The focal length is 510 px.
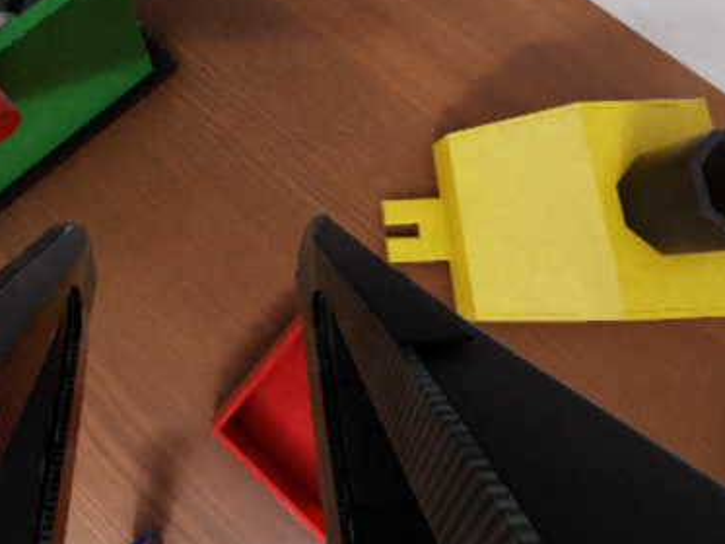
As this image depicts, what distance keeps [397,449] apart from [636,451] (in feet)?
0.064

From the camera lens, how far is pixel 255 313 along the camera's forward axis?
295 millimetres

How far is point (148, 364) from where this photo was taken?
0.278 metres

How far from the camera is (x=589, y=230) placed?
276mm

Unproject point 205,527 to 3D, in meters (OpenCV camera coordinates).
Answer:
(-0.087, 0.125, 0.285)

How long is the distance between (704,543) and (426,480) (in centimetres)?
1.8

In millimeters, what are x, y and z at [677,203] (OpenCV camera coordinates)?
(123, -34, 246)

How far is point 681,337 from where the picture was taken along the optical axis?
1.186 feet

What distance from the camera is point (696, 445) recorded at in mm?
358

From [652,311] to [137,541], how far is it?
0.875 ft

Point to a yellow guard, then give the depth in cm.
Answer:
(689, 193), 24.0 cm

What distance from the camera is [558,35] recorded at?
35.7 cm

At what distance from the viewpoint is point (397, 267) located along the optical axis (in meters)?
0.319

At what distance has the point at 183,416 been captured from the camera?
0.283m
